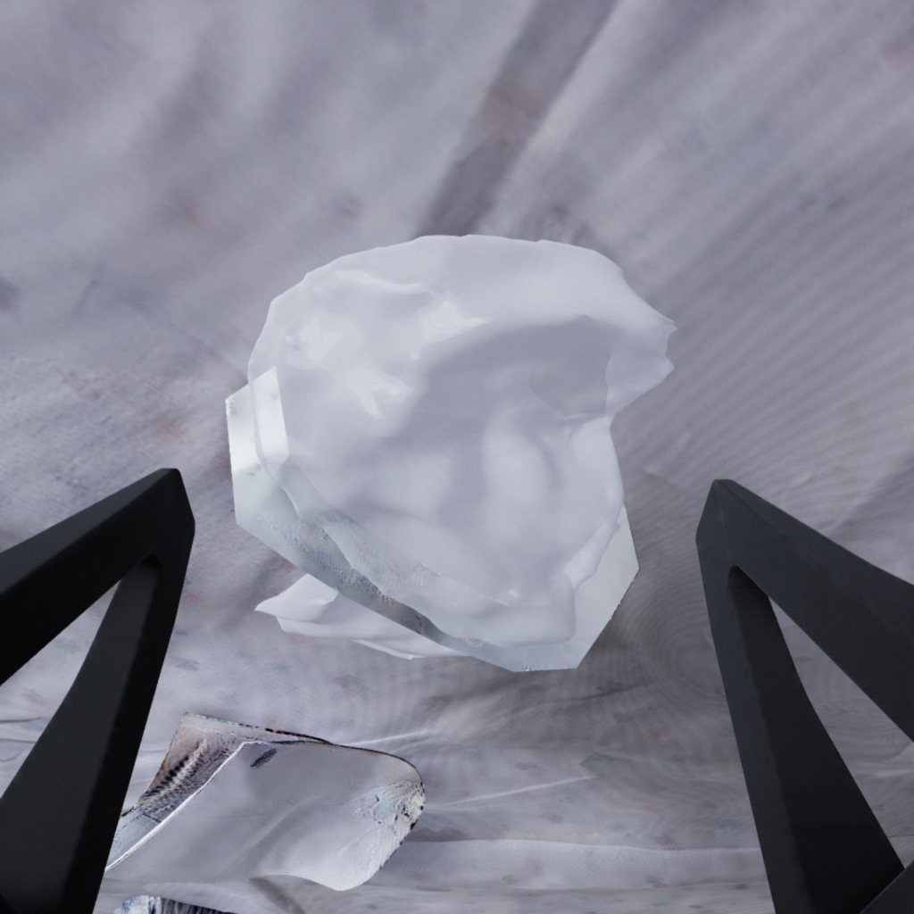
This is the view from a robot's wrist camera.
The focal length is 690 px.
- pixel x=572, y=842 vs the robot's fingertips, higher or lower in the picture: Lower.
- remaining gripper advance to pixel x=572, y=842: 4.2cm.
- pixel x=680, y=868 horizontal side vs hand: Right.
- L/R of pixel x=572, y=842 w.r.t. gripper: Right.
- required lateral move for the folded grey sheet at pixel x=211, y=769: Left.
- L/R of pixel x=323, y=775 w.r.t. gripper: Left.
